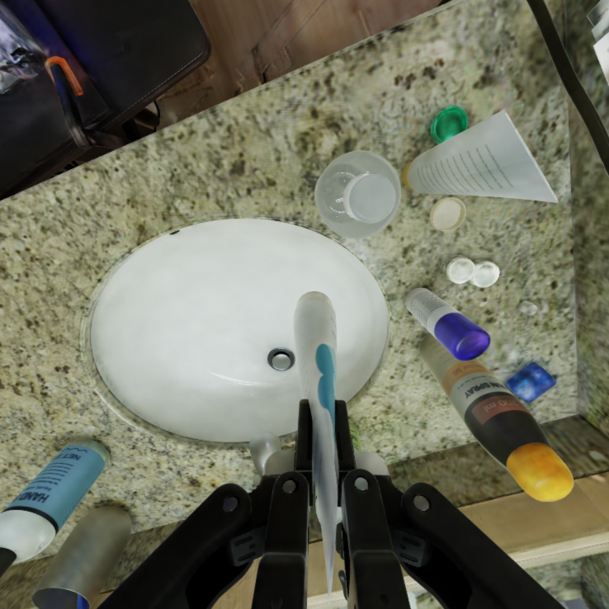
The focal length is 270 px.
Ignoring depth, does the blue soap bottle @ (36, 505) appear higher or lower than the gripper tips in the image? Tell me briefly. In the image, the blue soap bottle @ (36, 505) appears lower than the gripper tips.
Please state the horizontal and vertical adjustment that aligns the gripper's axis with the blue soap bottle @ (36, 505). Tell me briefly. Roughly 33.9 centimetres to the left and 25.0 centimetres down.
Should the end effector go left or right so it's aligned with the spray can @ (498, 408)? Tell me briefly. Going by the photo, right.
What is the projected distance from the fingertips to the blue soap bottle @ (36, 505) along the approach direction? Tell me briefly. Still 11.3 centimetres.
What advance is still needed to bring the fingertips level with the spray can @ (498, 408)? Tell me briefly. Approximately 7.7 centimetres.
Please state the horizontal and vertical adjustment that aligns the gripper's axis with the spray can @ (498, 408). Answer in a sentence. To line the gripper up with the spray can @ (498, 408) in its own frame, it should move 15.4 centimetres to the right and 6.8 centimetres down.
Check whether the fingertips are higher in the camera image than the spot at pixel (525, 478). Yes.
